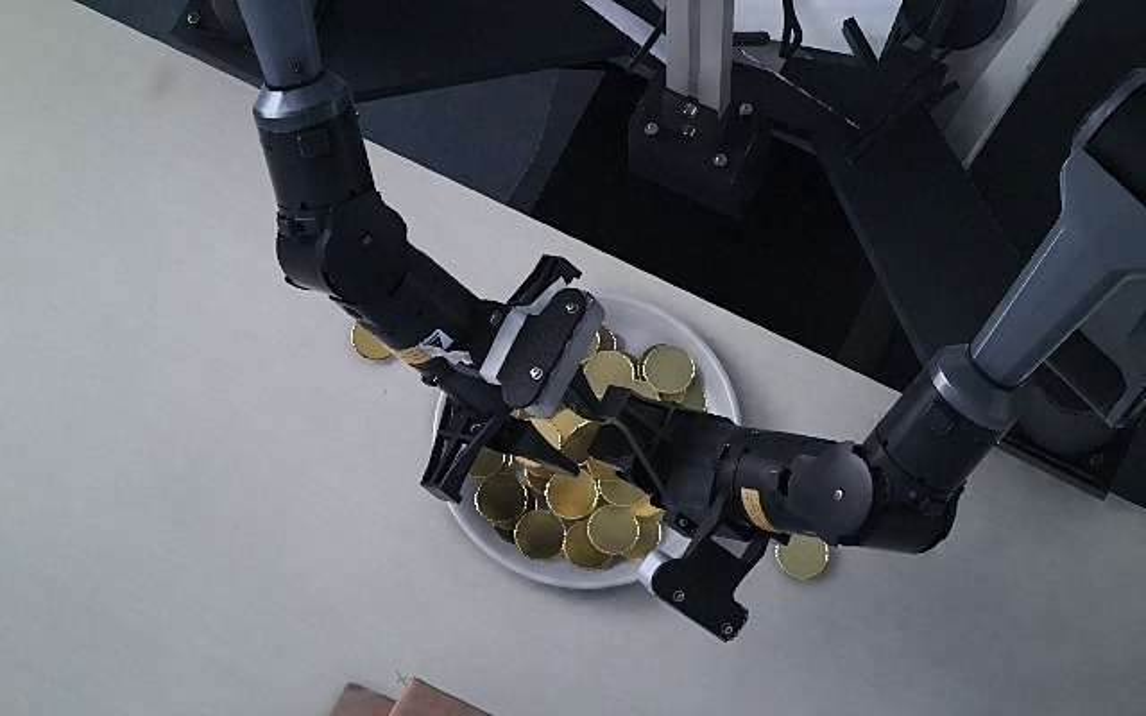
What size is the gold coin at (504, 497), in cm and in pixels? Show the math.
Real span ≈ 3.4 cm
Opposite edges: (476, 497), (528, 497)
Apparent span = 528 − 476 = 52 px
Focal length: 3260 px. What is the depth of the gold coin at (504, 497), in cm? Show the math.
Depth = focal length × real span ÷ apparent span = 3260 × 3.4 ÷ 52 = 213.2 cm
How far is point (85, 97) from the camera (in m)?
2.213
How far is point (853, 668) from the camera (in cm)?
208.6
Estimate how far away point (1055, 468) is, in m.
2.102
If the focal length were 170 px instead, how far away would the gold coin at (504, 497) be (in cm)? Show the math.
Depth = focal length × real span ÷ apparent span = 170 × 3.4 ÷ 52 = 11.1 cm
